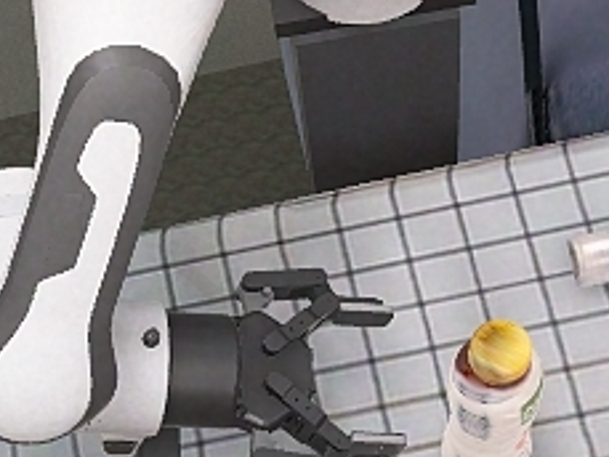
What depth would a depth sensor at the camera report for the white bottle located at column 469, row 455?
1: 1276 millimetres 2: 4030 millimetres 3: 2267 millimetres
1
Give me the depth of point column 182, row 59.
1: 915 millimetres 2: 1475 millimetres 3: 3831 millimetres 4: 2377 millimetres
1
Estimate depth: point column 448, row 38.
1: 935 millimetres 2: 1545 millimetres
2
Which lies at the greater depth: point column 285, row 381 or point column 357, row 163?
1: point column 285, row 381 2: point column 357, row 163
2
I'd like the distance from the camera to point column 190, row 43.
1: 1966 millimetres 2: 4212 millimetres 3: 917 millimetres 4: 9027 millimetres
3
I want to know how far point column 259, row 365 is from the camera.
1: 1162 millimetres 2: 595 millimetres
1
